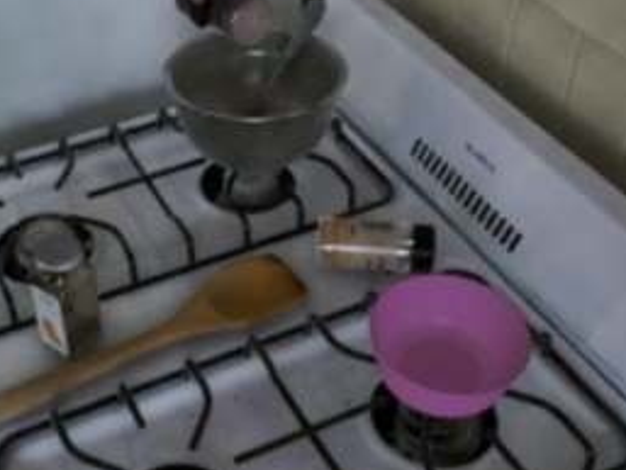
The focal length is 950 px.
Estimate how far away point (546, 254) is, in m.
0.812
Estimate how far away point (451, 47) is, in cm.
104.2
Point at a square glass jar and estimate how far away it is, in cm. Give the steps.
Pixel: (74, 303)
Opposite edges: (34, 304), (96, 291)
Apparent size = sqrt((96 - 34)**2 + (304 - 291)**2) = 63 px
Physical size ~ 5.2 cm
Distance = focal length * physical size / apparent size = 950 * 5.2 / 63 = 78.4 cm
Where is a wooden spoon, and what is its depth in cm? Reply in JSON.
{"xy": [274, 281], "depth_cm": 84.7}
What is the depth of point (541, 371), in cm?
79.8
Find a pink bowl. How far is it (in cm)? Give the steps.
Pixel: (437, 317)
Opposite edges: (389, 286), (500, 396)
Apparent size = sqrt((500 - 389)**2 + (396 - 286)**2) = 156 px
Physical size ~ 12.0 cm
Distance = focal length * physical size / apparent size = 950 * 12.0 / 156 = 73.1 cm
